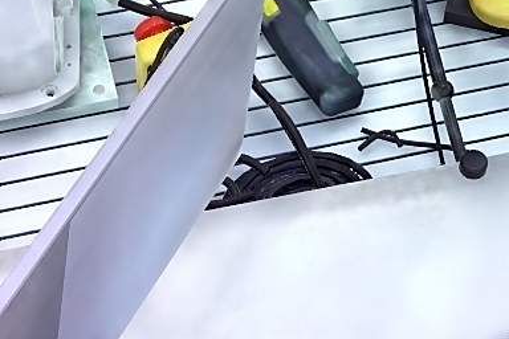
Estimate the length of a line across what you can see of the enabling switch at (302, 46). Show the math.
Actual span ≈ 6.0 cm
Edges: (281, 62), (329, 27)
Apparent span = √((329 - 281)² + (62 - 27)²) = 59 px
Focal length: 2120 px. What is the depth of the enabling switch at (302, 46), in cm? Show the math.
Depth = focal length × actual span / apparent span = 2120 × 6.0 / 59 = 215.6 cm
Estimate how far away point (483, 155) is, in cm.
205.6
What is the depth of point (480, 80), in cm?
219.9
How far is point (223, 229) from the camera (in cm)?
198.8
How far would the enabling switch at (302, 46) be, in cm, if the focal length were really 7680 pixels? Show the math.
Depth = focal length × actual span / apparent span = 7680 × 6.0 / 59 = 781.0 cm
